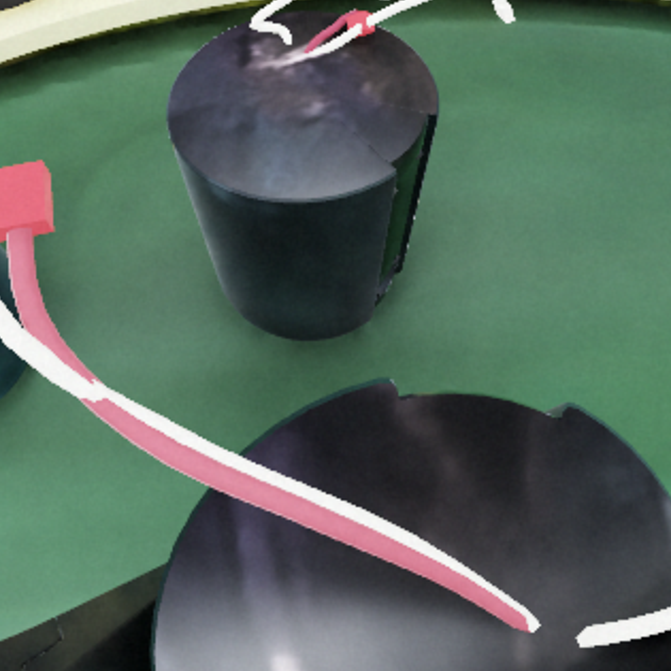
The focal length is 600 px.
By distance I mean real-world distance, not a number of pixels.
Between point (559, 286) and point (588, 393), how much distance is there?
0.049m

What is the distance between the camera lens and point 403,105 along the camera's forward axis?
0.157 metres

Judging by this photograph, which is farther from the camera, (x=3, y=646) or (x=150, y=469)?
(x=150, y=469)

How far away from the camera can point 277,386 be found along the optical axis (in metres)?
0.232

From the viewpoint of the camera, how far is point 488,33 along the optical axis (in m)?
0.308

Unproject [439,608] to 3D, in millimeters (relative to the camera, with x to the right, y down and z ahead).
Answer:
(12, 32, 66)

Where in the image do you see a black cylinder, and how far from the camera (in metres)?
[352, 599], 0.066 metres

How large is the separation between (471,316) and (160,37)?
0.231m

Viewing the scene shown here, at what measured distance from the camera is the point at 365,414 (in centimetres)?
7.3

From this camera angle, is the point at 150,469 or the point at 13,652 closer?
the point at 13,652

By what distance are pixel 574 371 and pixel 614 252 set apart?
0.066 m

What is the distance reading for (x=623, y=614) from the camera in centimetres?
6.6

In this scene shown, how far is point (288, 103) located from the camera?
0.156 meters

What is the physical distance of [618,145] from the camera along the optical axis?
0.281 m

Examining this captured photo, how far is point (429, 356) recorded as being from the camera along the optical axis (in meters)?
0.237

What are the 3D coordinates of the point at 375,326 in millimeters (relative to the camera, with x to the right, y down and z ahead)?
(16, -3, 241)

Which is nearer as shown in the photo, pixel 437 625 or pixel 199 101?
pixel 437 625
